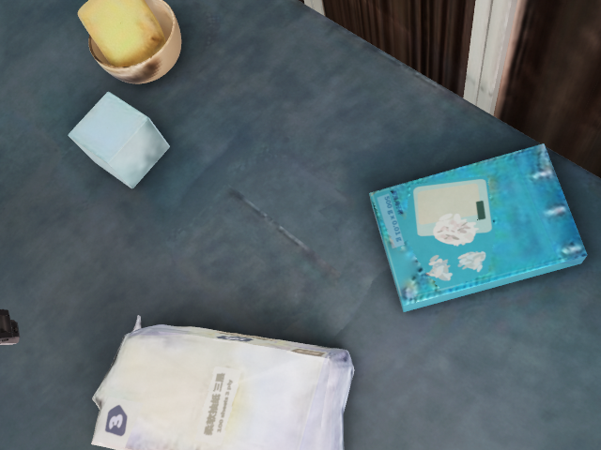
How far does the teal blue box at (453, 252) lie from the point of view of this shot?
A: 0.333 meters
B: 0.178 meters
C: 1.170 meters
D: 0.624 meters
D: 0.624 meters
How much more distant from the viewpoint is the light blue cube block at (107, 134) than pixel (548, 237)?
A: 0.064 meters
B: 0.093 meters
B: 0.093 meters
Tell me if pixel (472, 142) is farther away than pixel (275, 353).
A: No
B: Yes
B: Yes
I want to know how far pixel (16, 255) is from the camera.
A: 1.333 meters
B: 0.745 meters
B: 0.745 meters
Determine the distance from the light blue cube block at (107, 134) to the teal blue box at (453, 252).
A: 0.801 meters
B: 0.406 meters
B: 0.406 meters
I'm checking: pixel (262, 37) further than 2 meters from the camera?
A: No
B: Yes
A: No
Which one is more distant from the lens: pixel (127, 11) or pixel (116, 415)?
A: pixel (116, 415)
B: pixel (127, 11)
B: pixel (127, 11)
